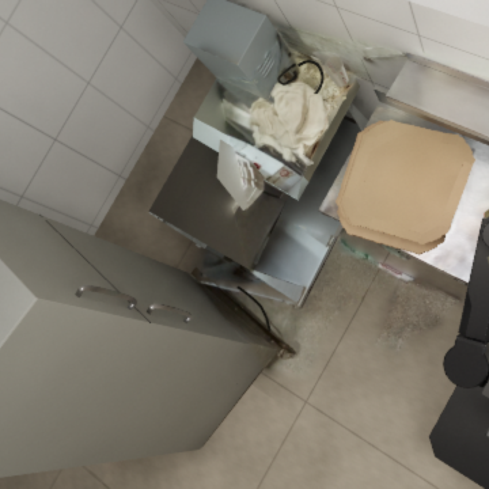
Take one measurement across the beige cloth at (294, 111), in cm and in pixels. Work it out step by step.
True span: about 32.2 cm
Edge pixels: (276, 149), (307, 86)
Apparent span = sqrt((307 - 276)^2 + (149 - 86)^2) = 70 px
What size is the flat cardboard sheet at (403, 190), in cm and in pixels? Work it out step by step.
True span: about 42.3 cm
Edge pixels: (388, 233), (427, 129)
Apparent span = sqrt((427 - 388)^2 + (233 - 129)^2) = 111 px
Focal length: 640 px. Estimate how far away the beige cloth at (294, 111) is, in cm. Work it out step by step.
Distance = focal length * true span / apparent span = 640 * 32.2 / 70 = 294.4 cm
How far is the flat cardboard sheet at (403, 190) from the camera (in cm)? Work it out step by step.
Distance = focal length * true span / apparent span = 640 * 42.3 / 111 = 243.9 cm
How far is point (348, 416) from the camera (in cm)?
318.4
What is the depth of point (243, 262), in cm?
293.3
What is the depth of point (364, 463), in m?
3.106
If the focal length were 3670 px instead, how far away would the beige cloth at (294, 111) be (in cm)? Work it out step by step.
Distance = focal length * true span / apparent span = 3670 * 32.2 / 70 = 1688.2 cm
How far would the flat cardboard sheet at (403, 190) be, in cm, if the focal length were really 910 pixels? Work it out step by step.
Distance = focal length * true span / apparent span = 910 * 42.3 / 111 = 346.8 cm
